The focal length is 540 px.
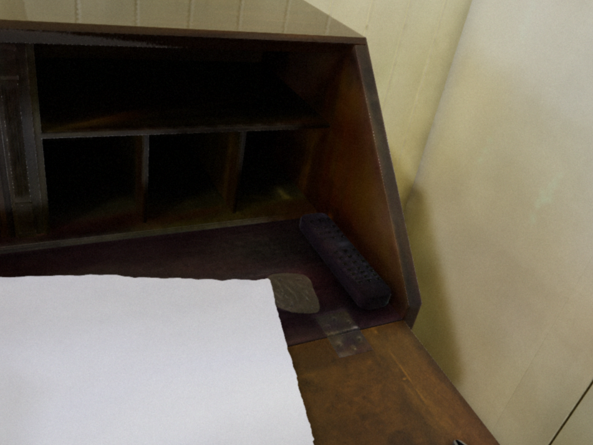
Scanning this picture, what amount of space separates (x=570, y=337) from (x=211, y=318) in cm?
70.0

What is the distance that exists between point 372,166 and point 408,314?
18.3 centimetres

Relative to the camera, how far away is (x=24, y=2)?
556mm

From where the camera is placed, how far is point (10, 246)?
62.1 cm

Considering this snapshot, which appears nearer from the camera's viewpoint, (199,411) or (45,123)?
(199,411)

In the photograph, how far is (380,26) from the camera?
1023 millimetres

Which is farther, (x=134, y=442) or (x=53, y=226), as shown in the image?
(x=53, y=226)

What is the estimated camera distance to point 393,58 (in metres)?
1.077

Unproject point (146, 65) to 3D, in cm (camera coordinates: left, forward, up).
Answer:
(22.1, 80.4, 23.1)

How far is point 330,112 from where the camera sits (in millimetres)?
739

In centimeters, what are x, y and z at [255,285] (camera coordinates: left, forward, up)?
(4.7, 63.2, -7.3)

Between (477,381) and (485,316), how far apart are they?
15.3 centimetres

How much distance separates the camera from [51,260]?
0.620 m

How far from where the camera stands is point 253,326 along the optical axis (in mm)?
582

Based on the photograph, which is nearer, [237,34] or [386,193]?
[237,34]

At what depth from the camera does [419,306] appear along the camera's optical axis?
642 millimetres

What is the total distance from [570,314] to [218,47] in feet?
2.494

